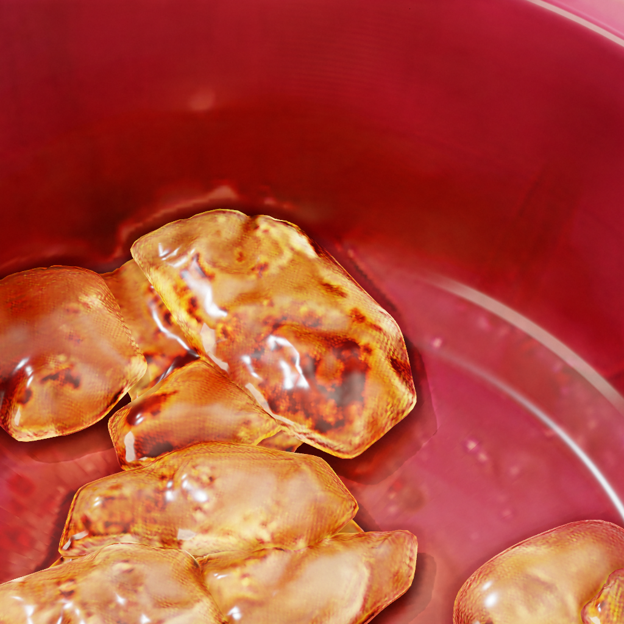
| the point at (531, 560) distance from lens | 533 mm |
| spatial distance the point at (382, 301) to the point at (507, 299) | 32 mm |
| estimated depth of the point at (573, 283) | 563 mm |
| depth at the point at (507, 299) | 578 mm |
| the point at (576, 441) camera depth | 571 mm |
